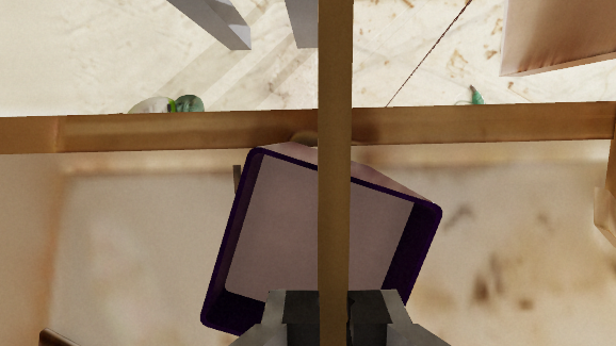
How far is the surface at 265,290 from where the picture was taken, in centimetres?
14.3

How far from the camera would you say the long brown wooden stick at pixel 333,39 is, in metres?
0.080

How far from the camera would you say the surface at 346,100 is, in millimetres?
82

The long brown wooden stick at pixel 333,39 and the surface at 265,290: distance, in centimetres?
11.1

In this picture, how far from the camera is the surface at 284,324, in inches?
3.0

